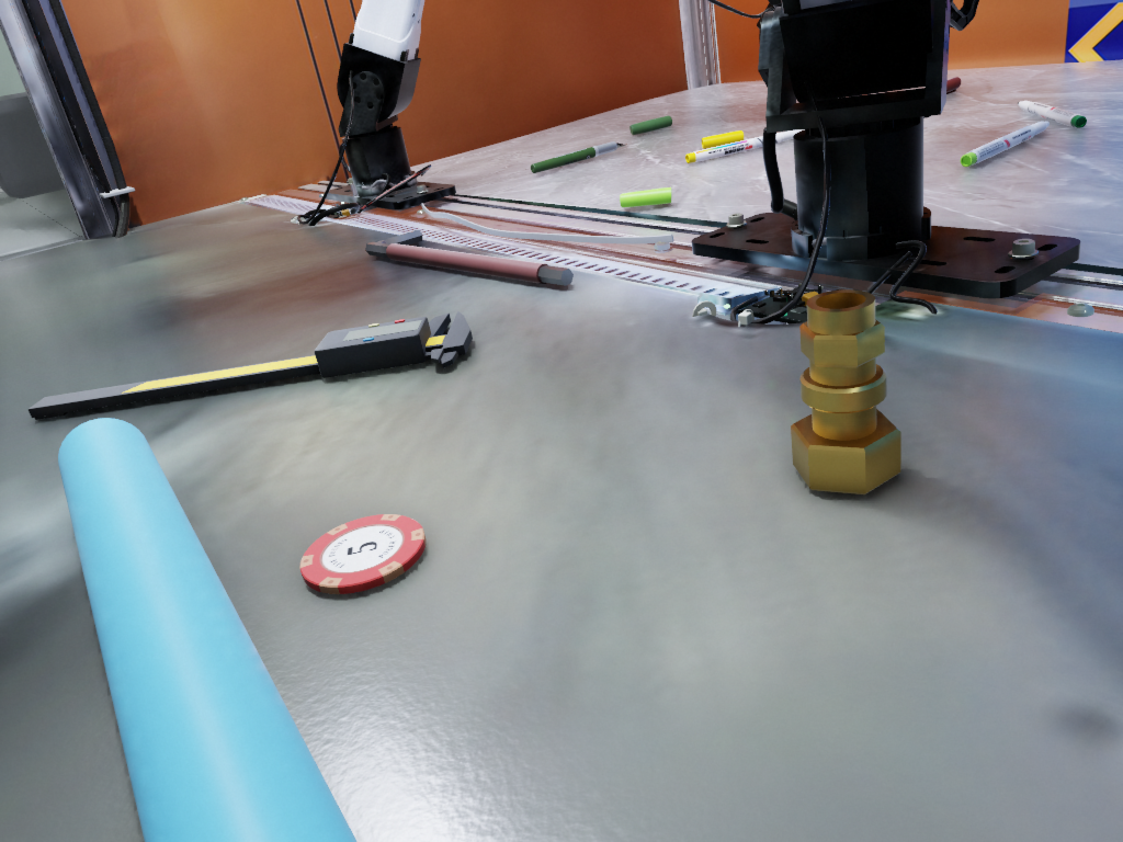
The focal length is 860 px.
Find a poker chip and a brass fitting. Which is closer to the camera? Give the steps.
Poker chip: at (389, 538), depth ≈ 27.6 cm
Brass fitting: at (842, 373), depth ≈ 24.8 cm
Depths: 24.8 < 27.6
Closer: brass fitting
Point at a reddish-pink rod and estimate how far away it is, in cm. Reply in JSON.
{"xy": [392, 249], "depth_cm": 63.8}
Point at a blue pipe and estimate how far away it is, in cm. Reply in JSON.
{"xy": [203, 716], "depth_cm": 16.5}
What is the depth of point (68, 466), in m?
0.30
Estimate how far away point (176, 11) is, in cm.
105.2
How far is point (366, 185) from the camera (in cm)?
90.3
